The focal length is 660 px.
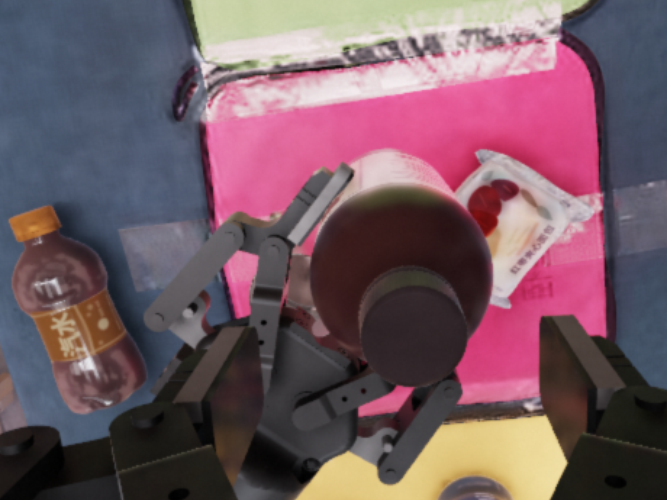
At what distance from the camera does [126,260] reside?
537 millimetres

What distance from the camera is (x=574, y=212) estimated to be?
1.552ft

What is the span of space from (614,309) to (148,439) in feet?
1.546

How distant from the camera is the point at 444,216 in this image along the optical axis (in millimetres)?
215

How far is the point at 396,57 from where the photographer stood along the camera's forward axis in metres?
0.468

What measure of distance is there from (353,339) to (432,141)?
29.5 cm

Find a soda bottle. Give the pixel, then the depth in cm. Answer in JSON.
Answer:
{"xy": [71, 310], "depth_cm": 49.2}

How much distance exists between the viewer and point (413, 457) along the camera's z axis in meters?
0.298

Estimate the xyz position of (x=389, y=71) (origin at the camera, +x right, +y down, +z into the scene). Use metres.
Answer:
(0.041, -0.129, 0.472)

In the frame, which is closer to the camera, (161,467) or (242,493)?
(161,467)

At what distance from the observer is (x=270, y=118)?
1.610 feet

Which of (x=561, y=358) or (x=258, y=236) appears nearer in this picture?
(x=561, y=358)

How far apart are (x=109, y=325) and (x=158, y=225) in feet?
0.274

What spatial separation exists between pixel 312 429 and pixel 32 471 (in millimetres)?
207

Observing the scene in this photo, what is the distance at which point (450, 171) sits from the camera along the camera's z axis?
488 mm

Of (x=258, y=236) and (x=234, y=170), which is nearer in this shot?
(x=258, y=236)

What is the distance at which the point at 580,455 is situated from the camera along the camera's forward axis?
81mm

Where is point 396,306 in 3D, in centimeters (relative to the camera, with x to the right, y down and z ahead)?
(1.7, 1.5, 17.8)
